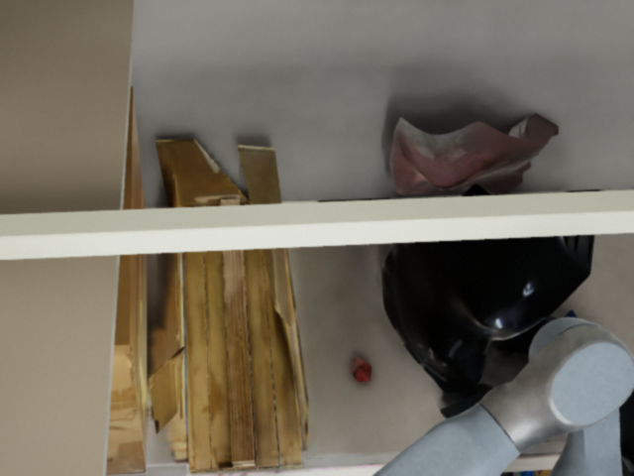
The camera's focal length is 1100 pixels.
From the surface at (206, 258), how far is the wooden slat located at (282, 414) (m)?
0.32
Tell me which of the wooden slat located at (282, 414) and the surface at (357, 148) is more distant from the lens.
surface at (357, 148)
how far away is the light brown wooden stick located at (240, 377) from the camera in this shot
I need it in m.
1.65
At what distance from the camera does the surface at (457, 160) appear (m)?
1.65
Tell me how far it is between the light brown wooden stick located at (240, 377) and the surface at (457, 160). I need it in m.
0.46
